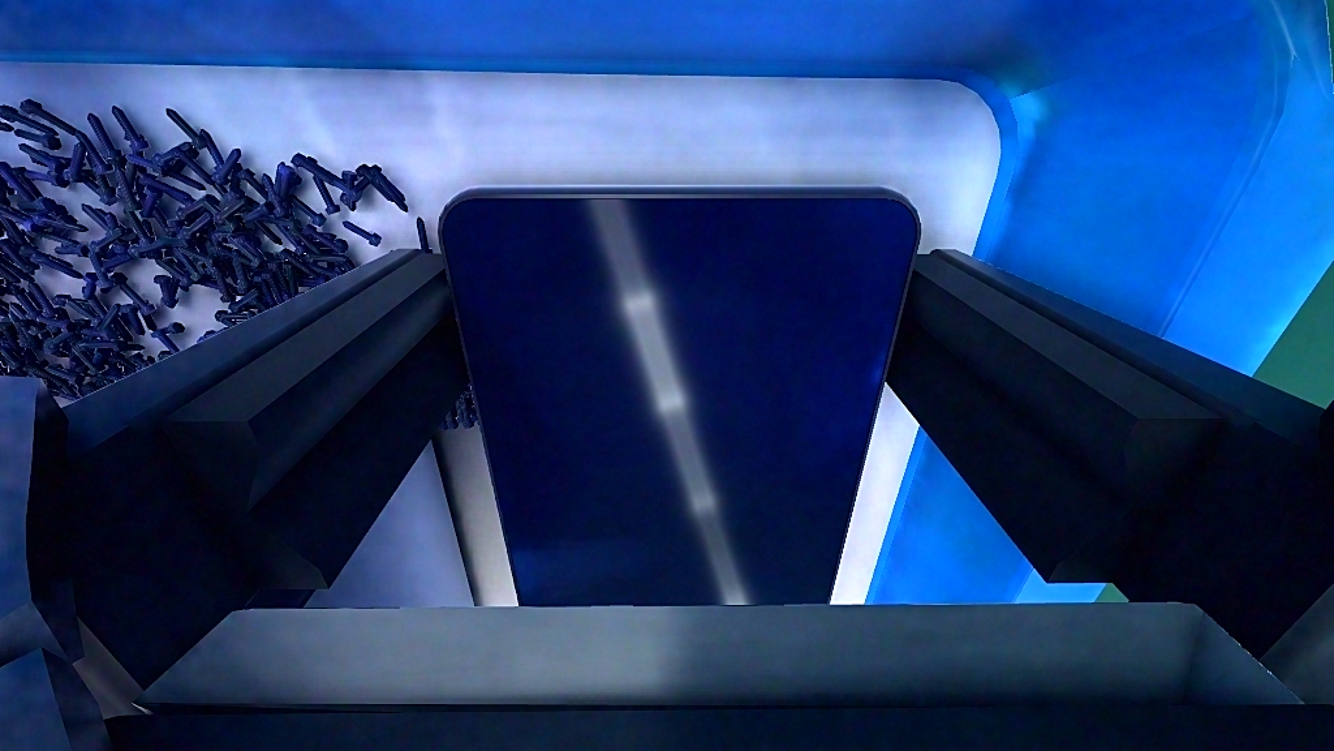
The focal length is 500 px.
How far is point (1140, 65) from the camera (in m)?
0.064
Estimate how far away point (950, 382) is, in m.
0.077
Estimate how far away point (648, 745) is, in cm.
2.0
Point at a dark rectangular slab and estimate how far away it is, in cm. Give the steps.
Location: (645, 432)
Edges: (473, 395), (881, 395)
Apparent size = 881 - 473 = 408 px
Actual size ≈ 7.6 cm
Distance = focal length × actual size / apparent size = 500 × 7.6 / 408 = 9.3 cm
